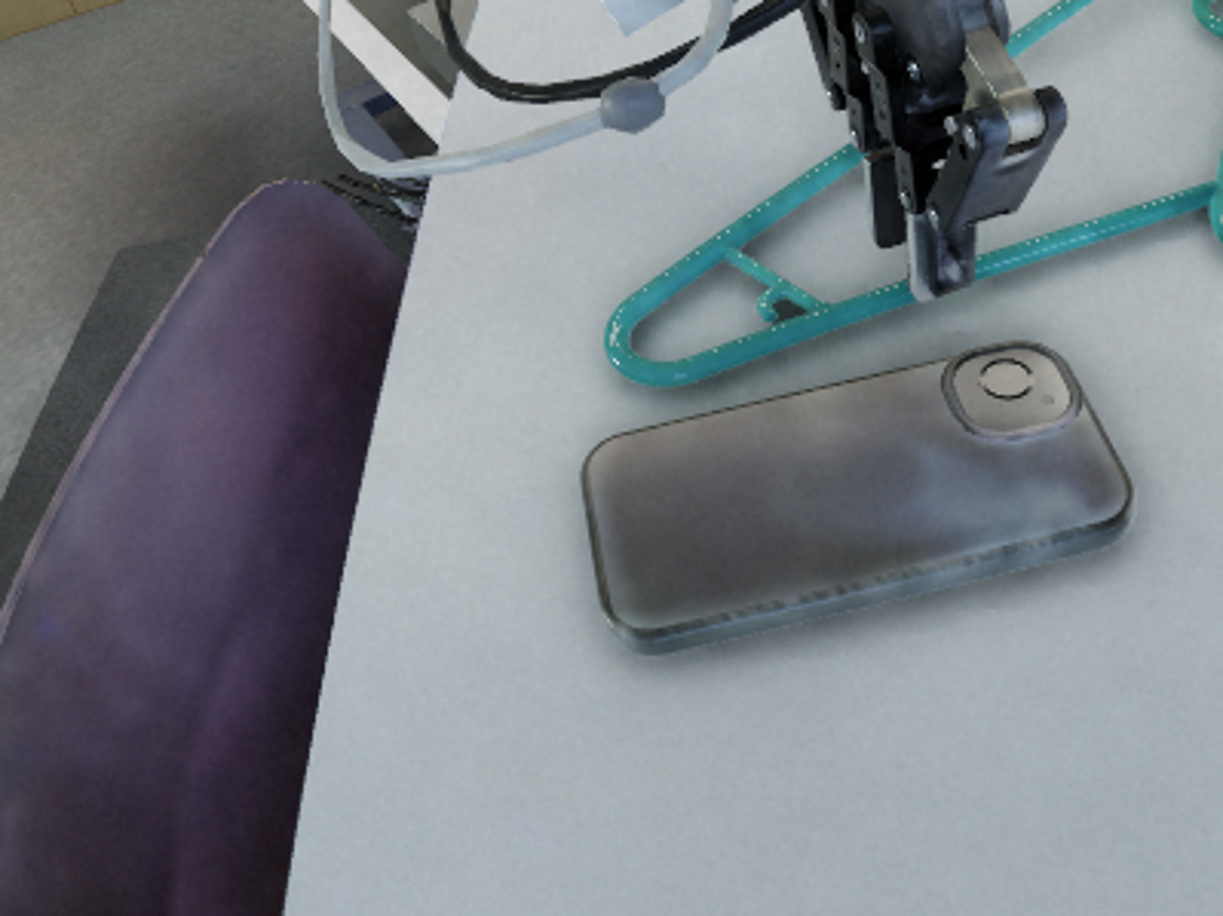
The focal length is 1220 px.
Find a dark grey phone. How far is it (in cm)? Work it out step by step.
Location: (890, 470)
Edges: (591, 556), (1105, 433)
Size in the image = √((1105 − 591)² + (556 − 433)²) = 529 px
True size ≈ 15.2 cm
Depth = focal length × true size ÷ size in the image = 1220 × 15.2 ÷ 529 = 35.1 cm
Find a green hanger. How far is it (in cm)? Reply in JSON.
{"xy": [1166, 206], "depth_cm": 39.5}
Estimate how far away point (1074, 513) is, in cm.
32.1
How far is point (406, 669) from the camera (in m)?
0.34
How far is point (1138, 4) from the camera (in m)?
0.50
